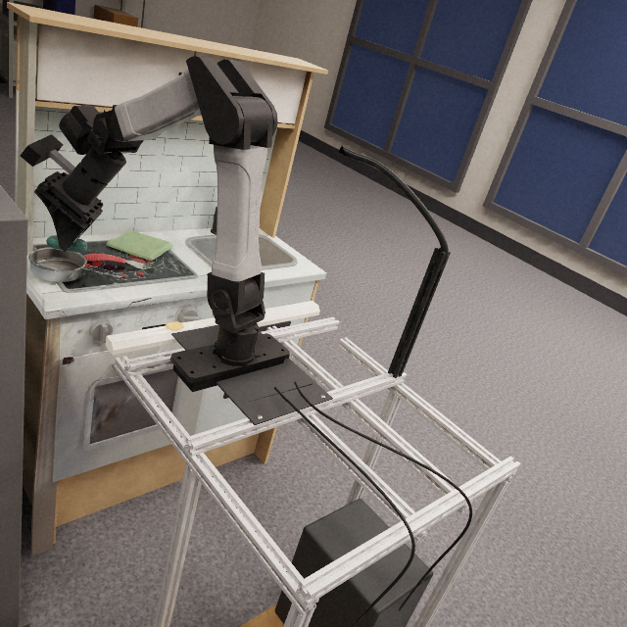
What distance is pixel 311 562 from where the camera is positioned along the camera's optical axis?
3.585 feet

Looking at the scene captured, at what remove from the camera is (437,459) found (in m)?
1.93

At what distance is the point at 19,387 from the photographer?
0.86 m

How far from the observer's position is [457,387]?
236.0 centimetres

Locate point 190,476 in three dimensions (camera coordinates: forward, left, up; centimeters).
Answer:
(81.0, 17.2, -22.8)

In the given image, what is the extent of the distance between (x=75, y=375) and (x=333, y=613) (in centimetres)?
65.3

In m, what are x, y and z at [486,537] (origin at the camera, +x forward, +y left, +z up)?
(1.677, -0.500, -0.648)

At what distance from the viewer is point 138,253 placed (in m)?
1.23

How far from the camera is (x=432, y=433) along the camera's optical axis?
6.715ft

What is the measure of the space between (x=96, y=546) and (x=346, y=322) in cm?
150.3

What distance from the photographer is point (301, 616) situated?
25.94 inches

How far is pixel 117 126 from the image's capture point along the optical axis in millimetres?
909

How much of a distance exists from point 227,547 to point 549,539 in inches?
38.24

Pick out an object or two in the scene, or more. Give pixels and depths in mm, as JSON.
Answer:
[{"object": "oven knob", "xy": [97, 328], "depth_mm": 1064}, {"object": "light green cloth", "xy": [137, 241], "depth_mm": 1280}, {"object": "silver pot", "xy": [67, 265], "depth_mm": 1122}]

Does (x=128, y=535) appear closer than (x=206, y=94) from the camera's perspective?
No

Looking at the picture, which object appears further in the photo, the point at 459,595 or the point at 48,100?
the point at 459,595

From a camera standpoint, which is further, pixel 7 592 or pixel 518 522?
pixel 518 522

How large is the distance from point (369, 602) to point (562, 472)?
1310mm
